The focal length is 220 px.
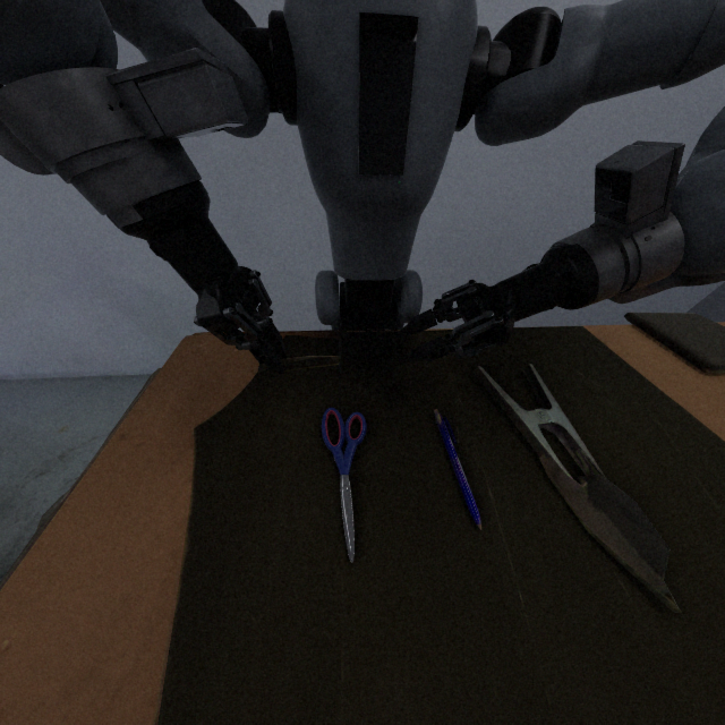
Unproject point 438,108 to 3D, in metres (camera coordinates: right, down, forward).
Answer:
(0.108, -0.360, 0.315)

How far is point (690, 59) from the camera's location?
271 millimetres

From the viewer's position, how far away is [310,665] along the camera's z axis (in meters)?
0.187

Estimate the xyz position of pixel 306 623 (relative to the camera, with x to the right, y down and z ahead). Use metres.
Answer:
(-0.051, 0.237, 0.202)

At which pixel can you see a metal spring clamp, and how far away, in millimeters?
(593, 503), 260 millimeters

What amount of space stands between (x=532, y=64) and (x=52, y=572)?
0.840 meters

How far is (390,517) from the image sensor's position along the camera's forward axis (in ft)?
0.851

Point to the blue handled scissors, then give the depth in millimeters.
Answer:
(348,519), 250 millimeters

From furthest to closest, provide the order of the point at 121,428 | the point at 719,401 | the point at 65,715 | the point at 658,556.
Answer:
the point at 719,401
the point at 121,428
the point at 658,556
the point at 65,715

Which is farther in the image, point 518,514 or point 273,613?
point 518,514

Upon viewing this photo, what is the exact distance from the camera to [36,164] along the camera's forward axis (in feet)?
0.460

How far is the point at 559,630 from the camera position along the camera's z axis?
0.203 metres

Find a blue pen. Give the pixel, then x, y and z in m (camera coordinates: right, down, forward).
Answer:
(446,436), at (0.120, 0.106, 0.318)

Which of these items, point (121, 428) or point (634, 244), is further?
point (121, 428)

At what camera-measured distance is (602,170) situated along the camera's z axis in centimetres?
17.8

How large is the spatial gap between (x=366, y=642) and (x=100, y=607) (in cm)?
24.8

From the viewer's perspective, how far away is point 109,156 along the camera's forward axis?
5.08 inches

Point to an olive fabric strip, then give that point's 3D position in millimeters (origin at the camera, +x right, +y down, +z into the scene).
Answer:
[295,366], at (-92, 5, 303)

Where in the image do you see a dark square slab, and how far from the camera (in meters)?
[682, 330], 0.498 meters

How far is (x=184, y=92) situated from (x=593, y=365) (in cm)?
65.8

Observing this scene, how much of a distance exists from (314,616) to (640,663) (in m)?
0.286

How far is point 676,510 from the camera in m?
0.272
